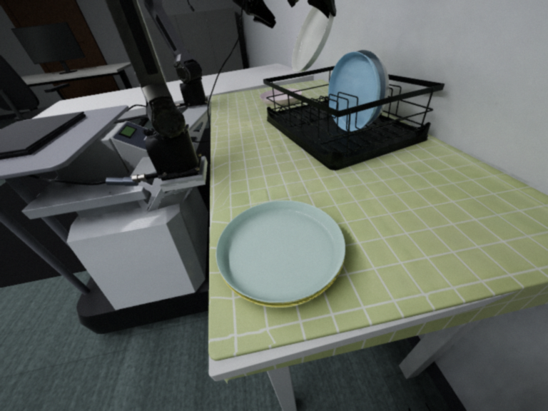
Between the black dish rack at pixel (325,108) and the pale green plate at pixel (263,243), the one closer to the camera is the pale green plate.
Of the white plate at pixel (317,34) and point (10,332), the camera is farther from point (10,332).
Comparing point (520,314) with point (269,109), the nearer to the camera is point (520,314).
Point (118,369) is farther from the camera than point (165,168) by 39.6 cm.
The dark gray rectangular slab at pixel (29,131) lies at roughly 69.2 cm from the camera.
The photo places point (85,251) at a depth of 74.5 cm.
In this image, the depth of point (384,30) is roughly 68.4 cm.
